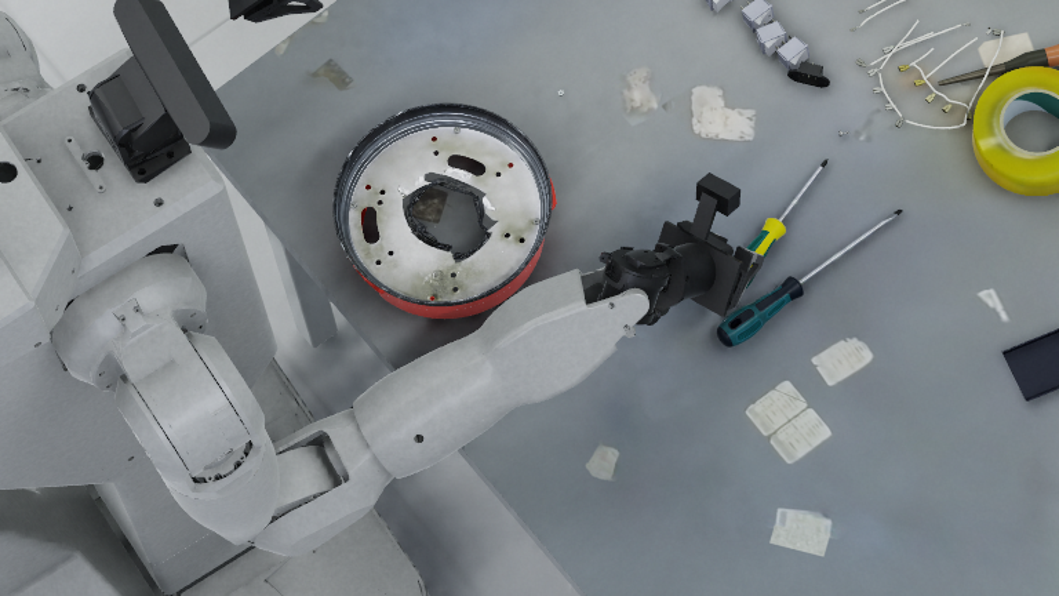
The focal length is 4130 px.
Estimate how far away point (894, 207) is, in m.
4.53
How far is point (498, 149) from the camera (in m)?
4.54
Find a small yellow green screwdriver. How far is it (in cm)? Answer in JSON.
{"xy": [772, 228], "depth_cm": 450.6}
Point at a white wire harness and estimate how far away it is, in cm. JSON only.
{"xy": [873, 72], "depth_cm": 459.6}
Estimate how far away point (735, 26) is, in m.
4.63
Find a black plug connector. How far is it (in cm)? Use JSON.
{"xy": [812, 75], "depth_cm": 457.8}
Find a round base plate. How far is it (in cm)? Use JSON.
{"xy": [419, 261], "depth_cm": 449.8}
